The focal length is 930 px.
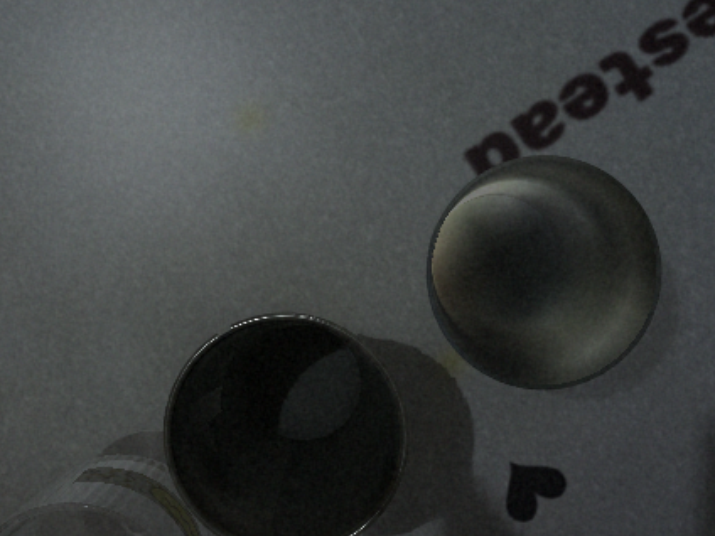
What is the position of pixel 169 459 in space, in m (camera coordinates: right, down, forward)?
(-0.061, 0.062, 0.305)

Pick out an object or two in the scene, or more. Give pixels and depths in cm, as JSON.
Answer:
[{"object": "metal cup", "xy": [302, 477], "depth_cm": 36.4}, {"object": "grey tumbler", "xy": [515, 270], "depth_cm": 40.0}]

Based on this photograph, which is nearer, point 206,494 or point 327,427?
point 206,494

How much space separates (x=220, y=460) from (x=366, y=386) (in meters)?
0.071

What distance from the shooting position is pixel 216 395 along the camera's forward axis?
357 mm

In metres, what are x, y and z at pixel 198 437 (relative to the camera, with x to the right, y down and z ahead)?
(-0.056, 0.060, 0.331)

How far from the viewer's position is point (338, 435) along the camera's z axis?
1.296ft

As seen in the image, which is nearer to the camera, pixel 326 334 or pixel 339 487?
pixel 339 487

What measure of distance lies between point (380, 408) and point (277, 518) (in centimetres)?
5.4

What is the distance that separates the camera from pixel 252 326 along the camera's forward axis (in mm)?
304

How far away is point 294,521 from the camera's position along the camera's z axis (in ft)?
1.073

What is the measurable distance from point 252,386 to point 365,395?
50 millimetres

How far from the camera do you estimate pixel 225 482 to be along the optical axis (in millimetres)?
334

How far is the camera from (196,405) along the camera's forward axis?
331mm

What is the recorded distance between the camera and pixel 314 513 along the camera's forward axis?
0.332 m

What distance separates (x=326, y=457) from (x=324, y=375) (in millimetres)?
39

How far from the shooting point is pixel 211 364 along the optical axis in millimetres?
330

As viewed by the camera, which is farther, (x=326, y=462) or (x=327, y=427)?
(x=327, y=427)
